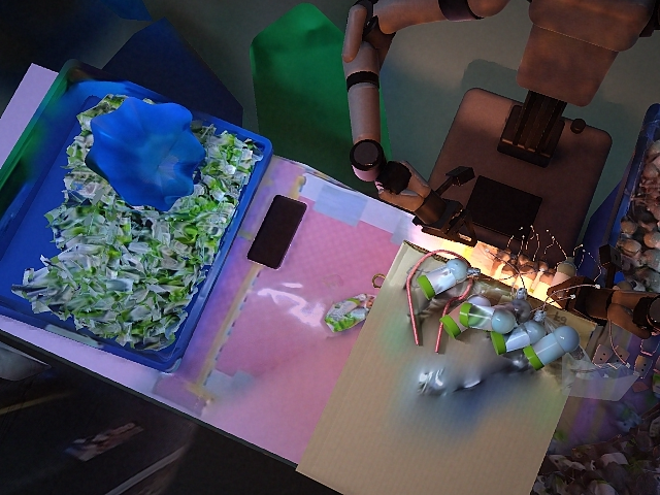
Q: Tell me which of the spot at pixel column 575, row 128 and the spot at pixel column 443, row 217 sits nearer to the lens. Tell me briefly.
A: The spot at pixel column 443, row 217 is closest.
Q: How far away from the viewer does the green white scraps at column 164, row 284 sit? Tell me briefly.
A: About 1.59 metres from the camera.
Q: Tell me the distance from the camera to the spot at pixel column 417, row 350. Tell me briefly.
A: Approximately 1.13 metres.
